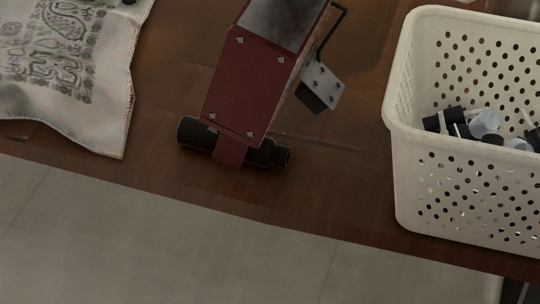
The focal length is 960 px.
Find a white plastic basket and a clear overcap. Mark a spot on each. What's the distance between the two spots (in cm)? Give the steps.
White plastic basket: pixel (470, 231), depth ≈ 67.7 cm
Clear overcap: pixel (487, 125), depth ≈ 71.9 cm
Offset across the image ≈ 7.9 cm
Depth offset = 71.9 - 67.7 = 4.2 cm
Distance = √(offset across the image² + depth offset²) = √(7.9² + 4.2²) = 8.9 cm
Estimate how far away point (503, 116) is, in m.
0.756
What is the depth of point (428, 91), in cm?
75.8
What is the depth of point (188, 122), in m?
0.738
